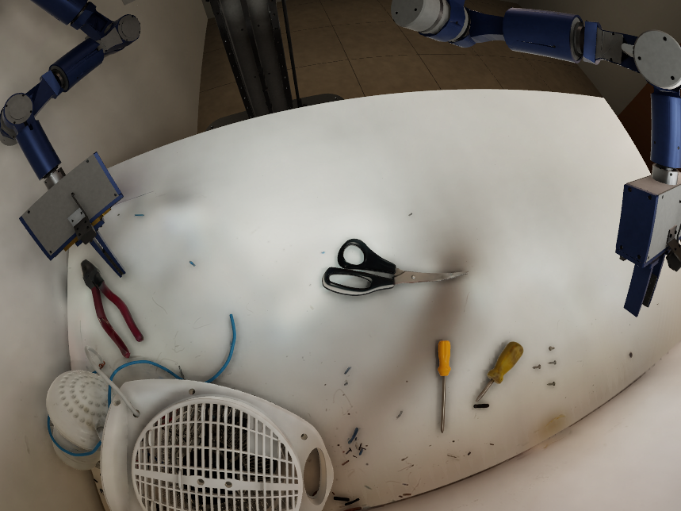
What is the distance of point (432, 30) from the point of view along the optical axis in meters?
0.31

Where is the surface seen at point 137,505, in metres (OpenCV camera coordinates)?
(-0.231, 0.278, 0.221)

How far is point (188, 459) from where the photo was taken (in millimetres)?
249

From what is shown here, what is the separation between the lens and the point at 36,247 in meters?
0.36

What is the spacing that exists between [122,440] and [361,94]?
5.549ft

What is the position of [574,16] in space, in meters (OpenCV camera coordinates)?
(0.246, -0.258, 0.198)

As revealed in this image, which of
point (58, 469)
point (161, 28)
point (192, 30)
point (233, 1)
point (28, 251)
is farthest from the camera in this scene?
point (192, 30)

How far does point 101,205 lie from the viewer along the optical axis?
36.3cm

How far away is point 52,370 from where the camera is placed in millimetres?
342

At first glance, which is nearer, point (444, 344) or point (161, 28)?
point (444, 344)

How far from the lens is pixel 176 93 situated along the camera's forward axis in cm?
118.6

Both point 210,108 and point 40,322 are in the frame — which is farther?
point 210,108

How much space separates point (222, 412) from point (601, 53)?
62.8 cm

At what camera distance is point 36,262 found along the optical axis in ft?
1.18

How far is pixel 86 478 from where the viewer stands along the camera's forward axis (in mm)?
312

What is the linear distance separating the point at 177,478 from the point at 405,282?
0.38 metres

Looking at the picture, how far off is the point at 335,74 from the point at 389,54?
40.2cm

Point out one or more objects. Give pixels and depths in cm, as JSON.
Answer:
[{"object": "yellow handled screwdriver", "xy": [444, 372], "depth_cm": 38.0}, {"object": "red handled pliers", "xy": [93, 278], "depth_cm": 42.8}, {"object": "stubby dirty yellow screwdriver", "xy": [503, 366], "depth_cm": 37.2}, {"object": "white casing cover", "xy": [297, 438], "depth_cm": 32.8}, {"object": "black handled scissors", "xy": [380, 264], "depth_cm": 43.3}]
